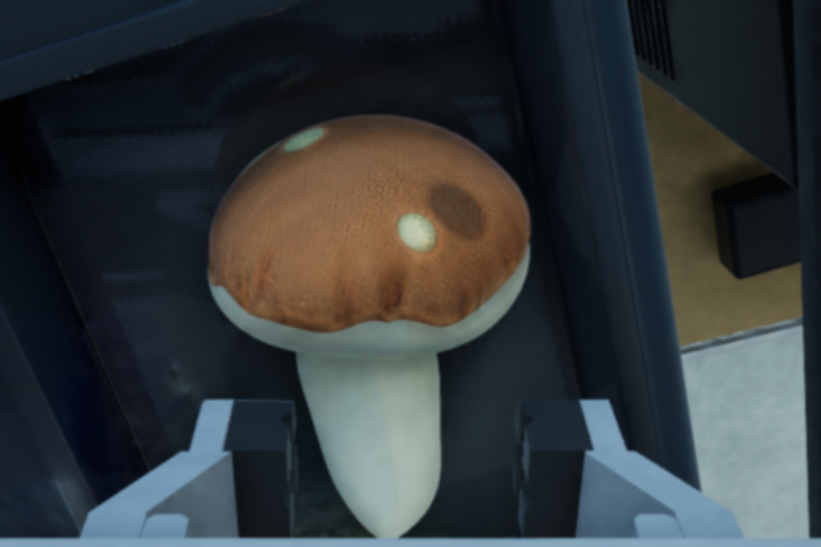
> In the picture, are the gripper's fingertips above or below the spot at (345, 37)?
below
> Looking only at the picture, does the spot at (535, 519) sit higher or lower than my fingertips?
lower
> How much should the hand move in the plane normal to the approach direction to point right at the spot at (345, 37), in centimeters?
left: 1.0 cm, then up: 5.6 cm
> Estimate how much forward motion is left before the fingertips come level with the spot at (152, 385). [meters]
0.029 m
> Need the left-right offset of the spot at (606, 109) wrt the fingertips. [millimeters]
right: 30 mm
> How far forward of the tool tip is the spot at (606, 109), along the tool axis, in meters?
0.010 m
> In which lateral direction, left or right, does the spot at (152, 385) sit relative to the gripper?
left
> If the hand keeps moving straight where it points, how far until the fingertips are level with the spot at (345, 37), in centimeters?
3.7 cm
